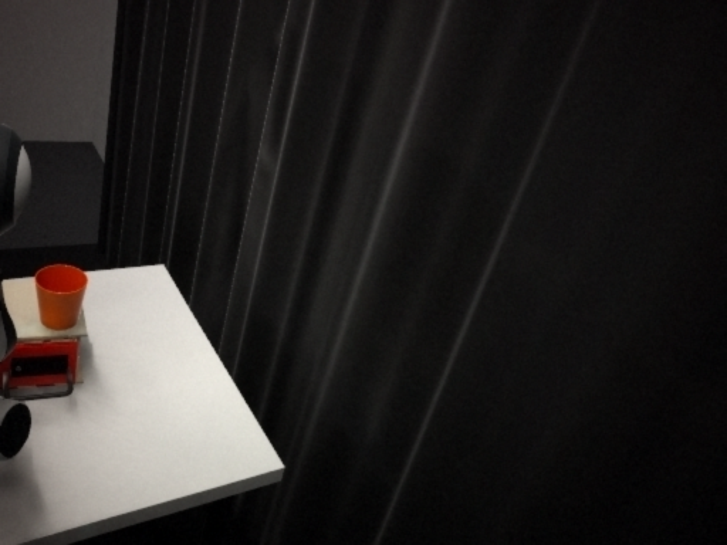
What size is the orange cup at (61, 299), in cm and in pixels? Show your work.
Actual size ≈ 10.5 cm
Edge pixels: (61, 265), (61, 330)
Apparent size = 330 - 265 = 65 px
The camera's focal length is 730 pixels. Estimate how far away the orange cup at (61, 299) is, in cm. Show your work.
Depth = focal length * actual size / apparent size = 730 * 10.5 / 65 = 117.9 cm
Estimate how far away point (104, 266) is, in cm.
277.6
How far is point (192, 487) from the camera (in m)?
1.13
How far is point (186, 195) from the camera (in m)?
2.00
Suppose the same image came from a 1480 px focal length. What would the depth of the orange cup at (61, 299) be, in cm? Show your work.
Depth = focal length * actual size / apparent size = 1480 * 10.5 / 65 = 239.1 cm
